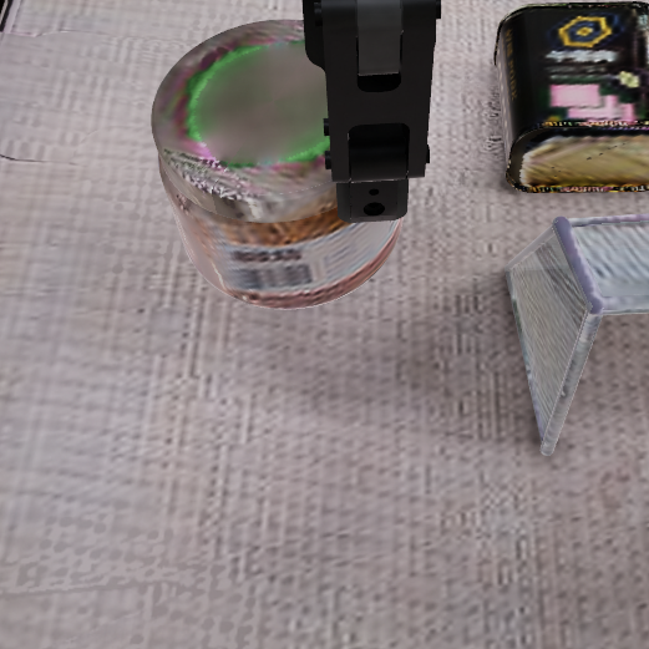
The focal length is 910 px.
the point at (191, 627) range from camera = 15.0 inches.
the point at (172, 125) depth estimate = 11.8 inches.
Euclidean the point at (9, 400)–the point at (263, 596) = 6.2 inches.
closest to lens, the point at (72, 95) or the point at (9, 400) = The point at (9, 400).
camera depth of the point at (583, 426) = 16.5 inches.
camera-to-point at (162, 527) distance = 15.9 inches.
